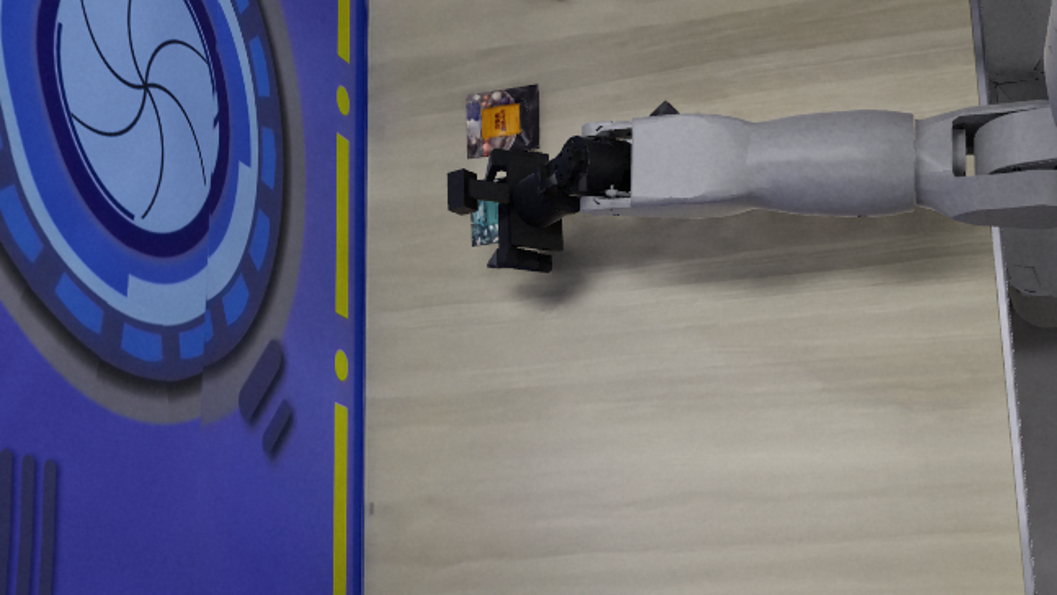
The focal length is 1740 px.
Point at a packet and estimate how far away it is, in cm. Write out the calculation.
Location: (520, 107)
Edges: (467, 127), (539, 116)
Apparent size = √((539 − 467)² + (127 − 116)²) = 73 px
True size ≈ 9.0 cm
Depth = focal length × true size / apparent size = 1740 × 9.0 / 73 = 214.5 cm
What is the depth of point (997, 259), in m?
1.874
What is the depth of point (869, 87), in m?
1.920
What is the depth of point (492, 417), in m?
1.983
